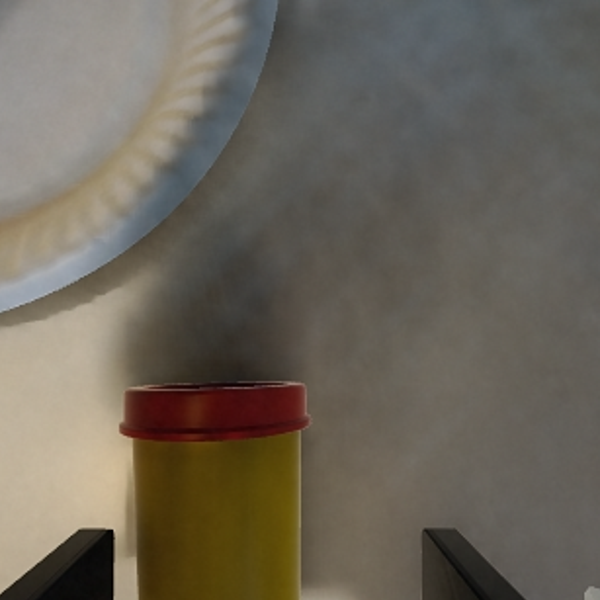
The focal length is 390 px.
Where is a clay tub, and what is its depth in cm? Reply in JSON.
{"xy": [192, 505], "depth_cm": 7.4}
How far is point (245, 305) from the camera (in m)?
0.121
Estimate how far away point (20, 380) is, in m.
0.119
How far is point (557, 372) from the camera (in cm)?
11.6
